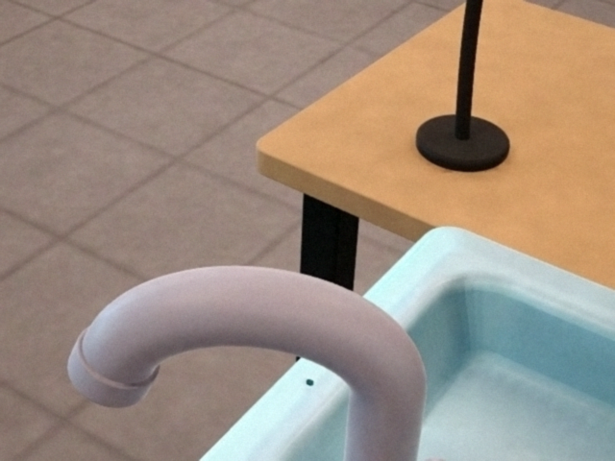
The straight-line distance between the spot at column 561, row 141 and the gray toy faucet spout @ column 307, row 309 is sixty-two centimetres.
The image puts the gray toy faucet spout @ column 307, row 309 at a depth of twenty-four centimetres.
Comparing how far the spot at column 346, row 91 and the spot at column 524, row 415 are from the camera, the nearer is the spot at column 524, row 415.
In the depth comparison of the spot at column 561, row 141 and the spot at column 294, row 409, the closer one is the spot at column 294, row 409.
distance from the spot at column 294, row 409 to the spot at column 346, row 91 is roughly forty-eight centimetres
The z-distance from the camera to the spot at column 414, row 294 is forty-nine centimetres.
From the viewpoint of this photo, the spot at column 478, row 361 is fifty-four centimetres away.
